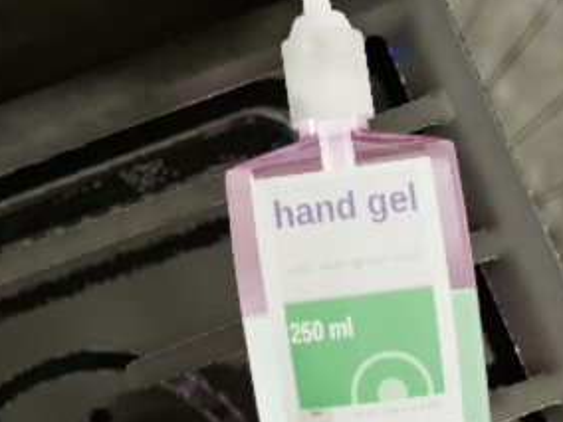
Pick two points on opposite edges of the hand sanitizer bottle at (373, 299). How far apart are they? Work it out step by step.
Physical span ≈ 7.1 cm
Edges: (242, 318), (475, 285)
Apparent span = √((475 - 242)² + (318 - 285)²) = 235 px
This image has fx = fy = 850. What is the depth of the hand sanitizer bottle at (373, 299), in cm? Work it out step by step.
Depth = focal length × physical span / apparent span = 850 × 7.1 / 235 = 25.7 cm
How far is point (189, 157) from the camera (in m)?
0.36
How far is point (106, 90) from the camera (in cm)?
31.3
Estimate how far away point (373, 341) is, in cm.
24.7
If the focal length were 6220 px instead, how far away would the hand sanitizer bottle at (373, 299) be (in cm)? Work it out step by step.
Depth = focal length × physical span / apparent span = 6220 × 7.1 / 235 = 187.9 cm
